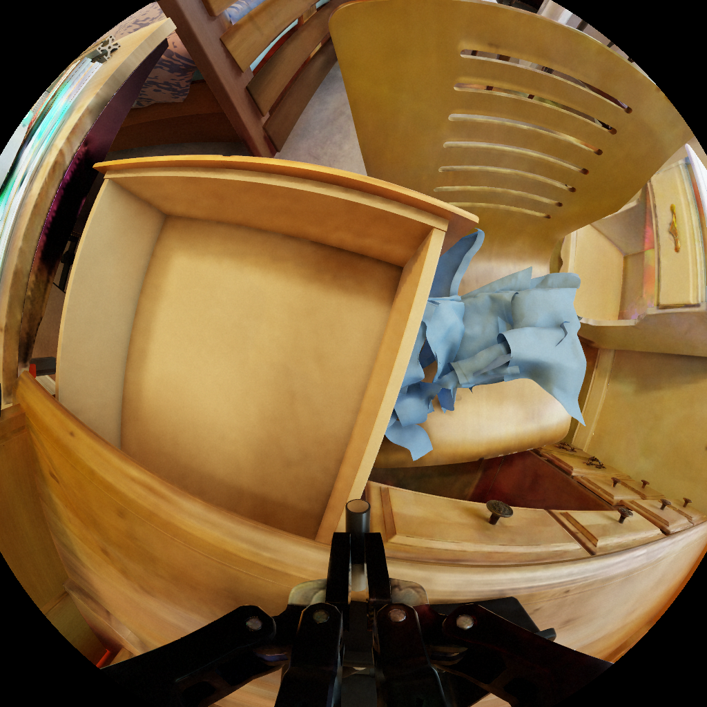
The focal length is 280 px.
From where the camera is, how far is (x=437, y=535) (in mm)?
191

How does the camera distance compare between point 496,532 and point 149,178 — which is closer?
point 149,178

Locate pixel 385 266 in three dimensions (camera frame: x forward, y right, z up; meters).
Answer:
(0.282, 0.034, 0.091)

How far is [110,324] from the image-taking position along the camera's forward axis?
0.789 feet

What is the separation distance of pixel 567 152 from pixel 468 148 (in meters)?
0.134

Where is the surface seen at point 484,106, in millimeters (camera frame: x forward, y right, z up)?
(176, 129, 243)

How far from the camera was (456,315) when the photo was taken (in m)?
0.384

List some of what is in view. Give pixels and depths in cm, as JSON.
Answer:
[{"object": "chair", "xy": [402, 109], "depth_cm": 18.7}, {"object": "blue cloth", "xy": [544, 324], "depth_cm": 32.5}]

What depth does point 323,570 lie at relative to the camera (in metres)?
0.132

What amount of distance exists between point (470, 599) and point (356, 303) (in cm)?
28.2

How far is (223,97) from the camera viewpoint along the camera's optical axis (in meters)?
0.472

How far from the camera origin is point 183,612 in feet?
0.435

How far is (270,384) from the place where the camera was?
28.9 centimetres

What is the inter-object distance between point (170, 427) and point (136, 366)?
0.301ft

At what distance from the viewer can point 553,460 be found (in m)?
0.564

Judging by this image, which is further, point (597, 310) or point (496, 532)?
point (597, 310)

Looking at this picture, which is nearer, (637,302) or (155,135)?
(637,302)

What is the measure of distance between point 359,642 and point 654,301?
824mm
